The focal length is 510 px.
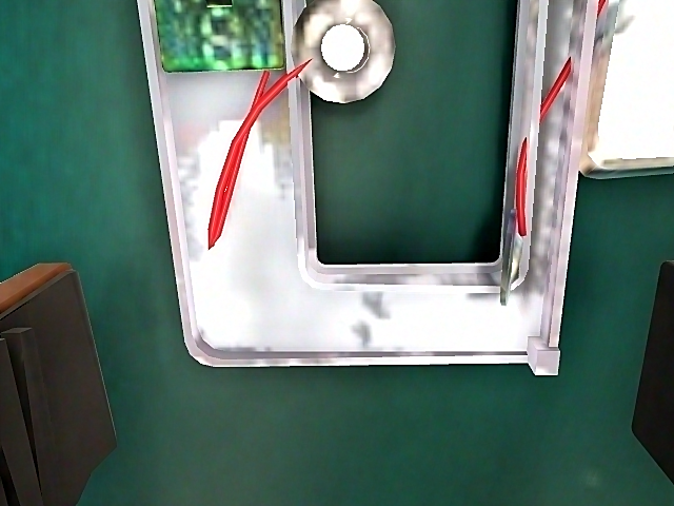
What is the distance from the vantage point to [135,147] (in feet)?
0.28

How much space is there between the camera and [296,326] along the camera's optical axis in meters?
0.09

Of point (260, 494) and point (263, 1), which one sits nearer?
point (263, 1)

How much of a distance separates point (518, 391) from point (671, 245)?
3.9 centimetres

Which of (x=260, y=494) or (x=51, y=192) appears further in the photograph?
(x=260, y=494)

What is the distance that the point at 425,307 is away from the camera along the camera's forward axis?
8.9 centimetres

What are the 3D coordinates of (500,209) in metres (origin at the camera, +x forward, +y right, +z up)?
(0.091, 0.029, 0.008)

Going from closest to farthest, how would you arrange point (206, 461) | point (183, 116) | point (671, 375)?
1. point (671, 375)
2. point (183, 116)
3. point (206, 461)

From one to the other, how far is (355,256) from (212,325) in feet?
0.09

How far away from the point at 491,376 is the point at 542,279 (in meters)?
0.03

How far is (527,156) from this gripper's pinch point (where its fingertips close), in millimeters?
38

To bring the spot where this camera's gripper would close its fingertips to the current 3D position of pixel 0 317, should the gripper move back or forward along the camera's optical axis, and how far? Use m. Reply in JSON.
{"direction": "back", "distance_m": 0.016}

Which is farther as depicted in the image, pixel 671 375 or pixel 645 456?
pixel 645 456

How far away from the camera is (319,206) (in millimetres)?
89

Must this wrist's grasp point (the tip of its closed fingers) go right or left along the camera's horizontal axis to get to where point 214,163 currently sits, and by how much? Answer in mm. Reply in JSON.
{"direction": "left", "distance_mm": 25}

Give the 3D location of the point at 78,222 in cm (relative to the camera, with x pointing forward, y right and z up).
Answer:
(8.8, -4.5, 0.5)

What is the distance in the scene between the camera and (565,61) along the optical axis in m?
0.08

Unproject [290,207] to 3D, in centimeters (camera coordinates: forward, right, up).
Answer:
(8.5, -0.8, 0.8)

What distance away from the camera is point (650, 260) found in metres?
0.10

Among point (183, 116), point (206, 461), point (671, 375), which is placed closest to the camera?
point (671, 375)

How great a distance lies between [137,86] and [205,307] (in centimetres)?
3.9

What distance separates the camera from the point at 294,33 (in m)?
0.07

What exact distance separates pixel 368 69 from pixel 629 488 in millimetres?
104

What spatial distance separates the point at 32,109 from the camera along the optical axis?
0.08m

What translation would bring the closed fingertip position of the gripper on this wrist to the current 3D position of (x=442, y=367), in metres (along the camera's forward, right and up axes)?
(0.032, 0.016, -0.009)

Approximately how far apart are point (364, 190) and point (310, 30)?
0.03 m

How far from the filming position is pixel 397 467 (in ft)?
0.35
